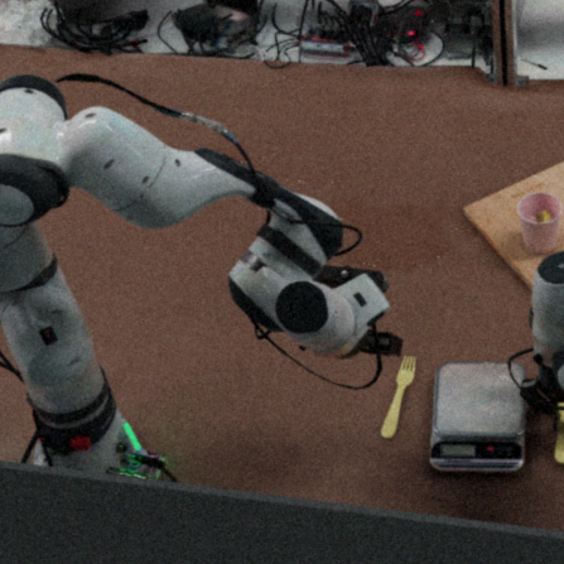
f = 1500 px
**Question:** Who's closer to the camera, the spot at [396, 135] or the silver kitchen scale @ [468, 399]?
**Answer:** the silver kitchen scale @ [468, 399]

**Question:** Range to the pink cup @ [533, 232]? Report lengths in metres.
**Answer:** 2.52m

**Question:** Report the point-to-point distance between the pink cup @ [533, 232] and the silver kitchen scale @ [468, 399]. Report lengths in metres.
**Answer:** 0.34m

